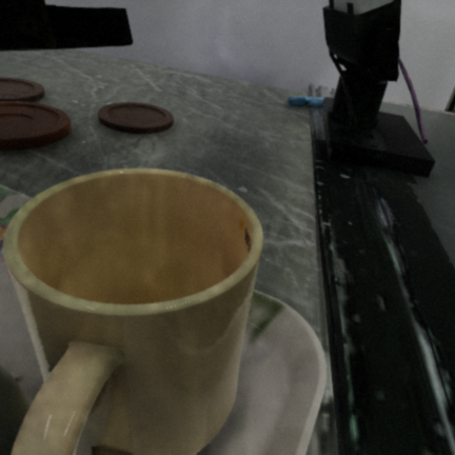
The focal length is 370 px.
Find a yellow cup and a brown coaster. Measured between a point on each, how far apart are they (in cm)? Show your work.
Yellow cup: at (123, 320), depth ≈ 9.5 cm
Brown coaster: at (117, 113), depth ≈ 46.3 cm
Difference in the image plane ≈ 22.6 cm
Depth difference = 46.3 − 9.5 = 36.8 cm
Total distance = √(difference in the image plane² + depth difference²) = √(22.6² + 36.8²) = 43.2 cm
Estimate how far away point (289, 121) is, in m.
0.564
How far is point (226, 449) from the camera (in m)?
0.162
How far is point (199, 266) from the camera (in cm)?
18.0
